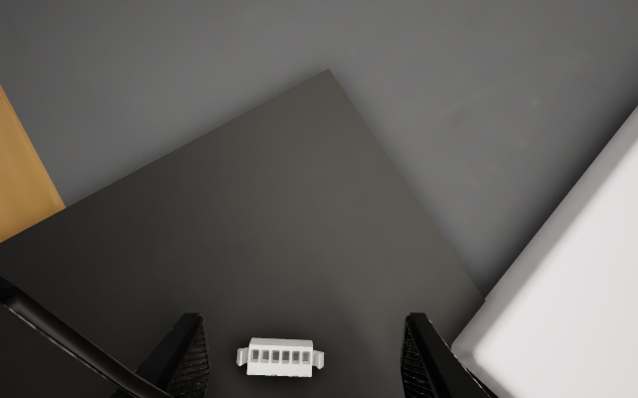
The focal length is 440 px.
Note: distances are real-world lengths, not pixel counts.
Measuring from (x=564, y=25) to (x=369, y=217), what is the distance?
0.143m

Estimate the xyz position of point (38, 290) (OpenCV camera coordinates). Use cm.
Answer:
(-10.8, 3.5, 16.8)

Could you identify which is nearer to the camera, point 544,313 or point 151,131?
point 544,313

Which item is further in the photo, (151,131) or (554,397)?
(151,131)

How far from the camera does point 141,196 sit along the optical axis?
17.8 centimetres

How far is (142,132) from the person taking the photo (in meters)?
0.191

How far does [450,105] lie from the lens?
20.4 centimetres

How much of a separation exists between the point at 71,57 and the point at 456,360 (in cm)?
20.0

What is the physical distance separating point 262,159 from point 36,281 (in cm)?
9.9

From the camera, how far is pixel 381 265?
178mm

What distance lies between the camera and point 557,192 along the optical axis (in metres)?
0.197

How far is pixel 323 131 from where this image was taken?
7.47 inches

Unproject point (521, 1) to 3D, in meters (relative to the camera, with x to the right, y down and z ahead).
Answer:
(0.102, -0.099, 0.219)

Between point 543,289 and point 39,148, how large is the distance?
0.210m

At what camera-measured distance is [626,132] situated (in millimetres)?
190

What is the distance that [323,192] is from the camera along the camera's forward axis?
0.602 ft

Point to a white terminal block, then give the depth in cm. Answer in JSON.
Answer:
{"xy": [262, 357], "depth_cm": 16.0}

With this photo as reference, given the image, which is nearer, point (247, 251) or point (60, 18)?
point (247, 251)
